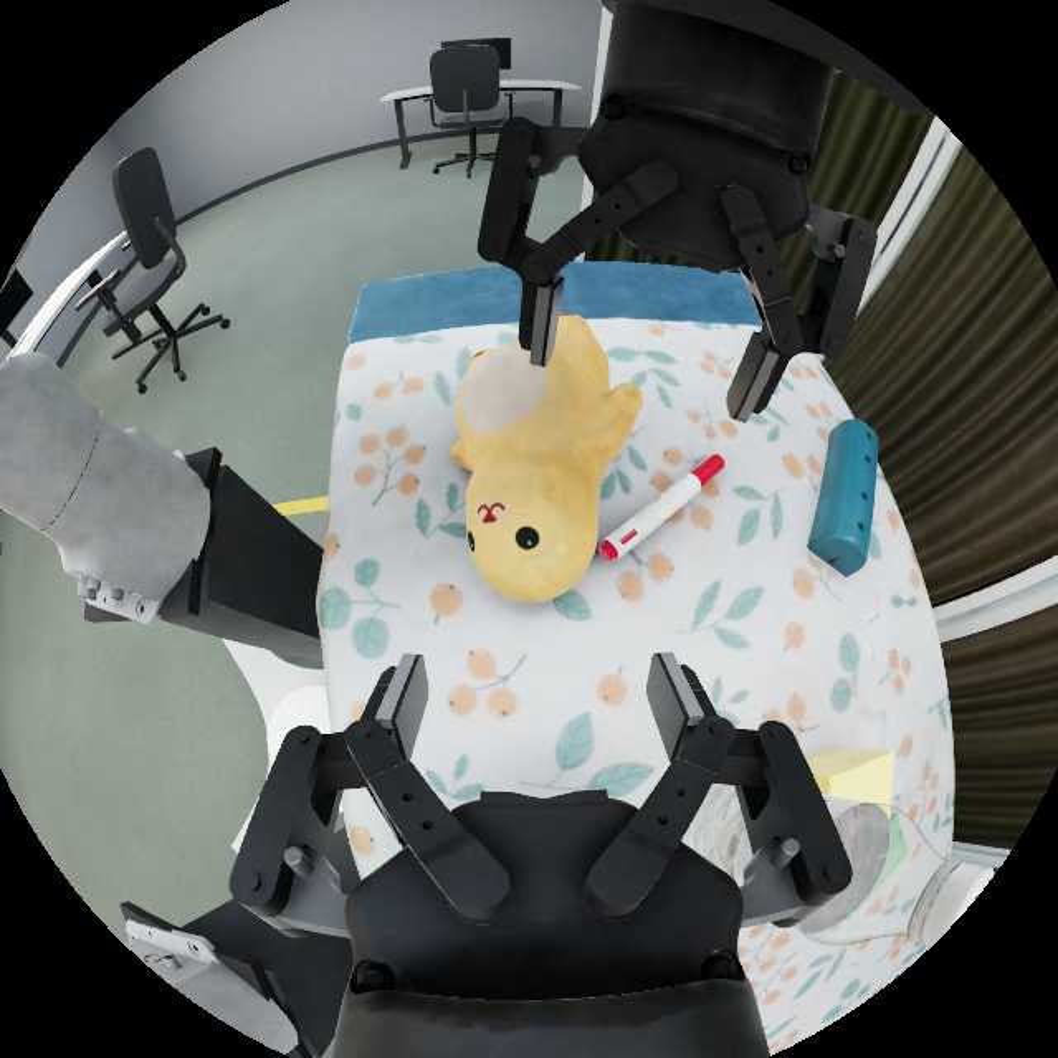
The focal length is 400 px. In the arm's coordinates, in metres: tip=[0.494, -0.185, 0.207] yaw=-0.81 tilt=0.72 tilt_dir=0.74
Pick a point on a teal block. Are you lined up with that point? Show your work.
Teal block: at (845, 544)
Spot straight below the gripper: (530, 675)
Gap right in the picture ≈ 0.265 m
Gap up in the picture ≈ 0.082 m
Picture right, in the arm's axes = (cos(yaw), sin(yaw)) = (cos(-0.81), sin(-0.81)) = (0.689, -0.724)
Picture up, in the arm's axes = (-sin(yaw), cos(yaw)) = (0.724, 0.689)
Move = gap right * picture right + gap up * picture up = 0.265 * (0.689, -0.724) + 0.082 * (0.724, 0.689) = (0.242, -0.135) m
Target = tip + move = (0.494, -0.185) + (0.242, -0.135) = (0.736, -0.320) m
Length of the move = sqrt(0.242^2 + (-0.135)^2) = 0.277 m
Lined up (within 0.02 m)? 0.277 >= 0.02, so no
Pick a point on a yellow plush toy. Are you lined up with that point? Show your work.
Yellow plush toy: at (534, 450)
Spot straight below the gripper: (530, 675)
Gap right in the picture ≈ 0.000 m
Gap up in the picture ≈ 0.119 m
Picture right, in the arm's axes = (cos(yaw), sin(yaw)) = (cos(-0.81), sin(-0.81)) = (0.689, -0.724)
Picture up, in the arm's axes = (-sin(yaw), cos(yaw)) = (0.724, 0.689)
Move = gap right * picture right + gap up * picture up = 0.000 * (0.689, -0.724) + 0.119 * (0.724, 0.689) = (0.086, 0.082) m
Target = tip + move = (0.494, -0.185) + (0.086, 0.082) = (0.580, -0.103) m
Length of the move = sqrt(0.086^2 + 0.082^2) = 0.119 m
Lined up (within 0.02 m)? 0.119 >= 0.02, so no
